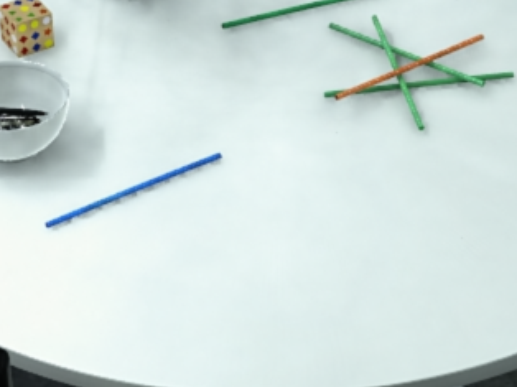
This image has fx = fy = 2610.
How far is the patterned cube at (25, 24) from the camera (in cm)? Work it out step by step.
Actual size ≈ 7.3 cm
Edge pixels: (18, 0), (35, 52)
Size in the image = √((35 − 18)² + (52 − 0)²) = 55 px
Depth = focal length × actual size ÷ size in the image = 2610 × 7.3 ÷ 55 = 346.4 cm
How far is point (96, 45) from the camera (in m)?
3.472
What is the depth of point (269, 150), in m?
3.283
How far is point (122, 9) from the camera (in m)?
3.541
